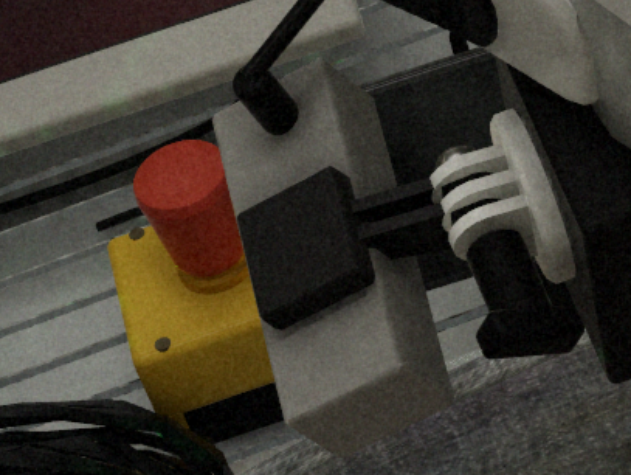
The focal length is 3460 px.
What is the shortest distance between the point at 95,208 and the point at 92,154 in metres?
0.03

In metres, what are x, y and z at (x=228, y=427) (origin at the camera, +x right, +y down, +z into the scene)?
(-0.031, 0.067, 1.216)

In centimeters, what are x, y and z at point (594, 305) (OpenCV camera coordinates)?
(5.3, 1.3, 66.2)

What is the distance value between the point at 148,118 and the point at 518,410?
47.0 centimetres

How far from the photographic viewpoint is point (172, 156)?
1.18 meters

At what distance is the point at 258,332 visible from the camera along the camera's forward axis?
3.895 feet

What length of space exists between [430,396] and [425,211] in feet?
0.12

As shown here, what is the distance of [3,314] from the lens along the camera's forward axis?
1.30 m

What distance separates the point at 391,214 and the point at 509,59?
4.4 cm

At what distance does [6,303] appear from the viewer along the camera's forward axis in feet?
4.28

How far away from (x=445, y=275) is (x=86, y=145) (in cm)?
23.4

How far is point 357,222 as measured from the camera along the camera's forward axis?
0.67 meters

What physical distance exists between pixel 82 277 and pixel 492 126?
0.64 m

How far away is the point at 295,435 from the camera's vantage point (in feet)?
4.00

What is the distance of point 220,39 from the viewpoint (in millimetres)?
1279

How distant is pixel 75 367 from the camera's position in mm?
1269

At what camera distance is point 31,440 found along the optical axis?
1.20 metres

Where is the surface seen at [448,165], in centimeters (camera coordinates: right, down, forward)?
(2.6, -1.4, 66.6)
